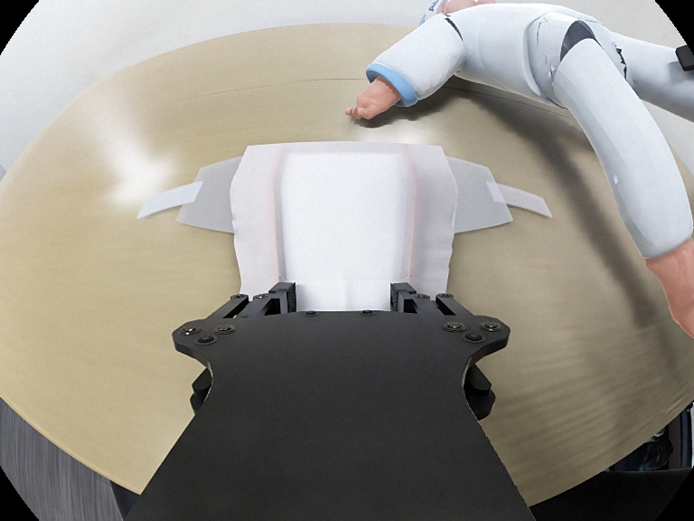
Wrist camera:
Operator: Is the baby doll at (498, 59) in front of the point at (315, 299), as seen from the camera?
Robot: no
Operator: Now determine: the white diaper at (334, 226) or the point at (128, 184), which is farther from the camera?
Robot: the point at (128, 184)
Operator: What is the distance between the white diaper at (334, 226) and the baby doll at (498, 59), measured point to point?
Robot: about 8.3 in
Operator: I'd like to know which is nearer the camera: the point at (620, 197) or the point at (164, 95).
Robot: the point at (620, 197)
